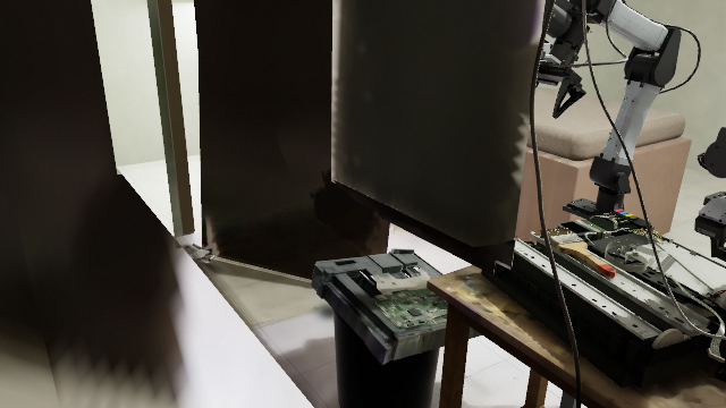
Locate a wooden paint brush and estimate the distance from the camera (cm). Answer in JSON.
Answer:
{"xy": [576, 243], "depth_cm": 109.6}

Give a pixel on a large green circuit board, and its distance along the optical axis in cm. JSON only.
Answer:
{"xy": [408, 321], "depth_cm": 139.3}

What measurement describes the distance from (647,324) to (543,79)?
60.7 cm

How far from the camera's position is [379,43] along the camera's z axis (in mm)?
1126

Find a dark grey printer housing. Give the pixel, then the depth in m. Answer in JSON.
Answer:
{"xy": [364, 287], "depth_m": 1.641}

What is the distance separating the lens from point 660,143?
262.7 cm

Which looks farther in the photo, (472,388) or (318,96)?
(318,96)

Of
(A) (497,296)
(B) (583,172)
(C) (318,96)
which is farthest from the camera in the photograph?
(B) (583,172)

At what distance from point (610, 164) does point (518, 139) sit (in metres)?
0.596

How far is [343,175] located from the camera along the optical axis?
1.331 meters

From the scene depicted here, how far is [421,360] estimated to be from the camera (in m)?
1.514

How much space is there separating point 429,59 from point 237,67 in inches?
54.58

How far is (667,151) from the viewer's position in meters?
2.609

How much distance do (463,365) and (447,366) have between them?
1.30 inches

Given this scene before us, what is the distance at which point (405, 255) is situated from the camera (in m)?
1.792

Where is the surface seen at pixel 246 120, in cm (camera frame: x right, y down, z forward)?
(-47.4, -34.0, 226.8)

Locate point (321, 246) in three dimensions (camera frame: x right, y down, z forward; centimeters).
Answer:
(-17.0, 17.5, 229.1)

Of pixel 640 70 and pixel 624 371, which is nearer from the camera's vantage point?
pixel 624 371

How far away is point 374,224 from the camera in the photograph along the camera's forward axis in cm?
216.2

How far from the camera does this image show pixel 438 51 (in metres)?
0.984
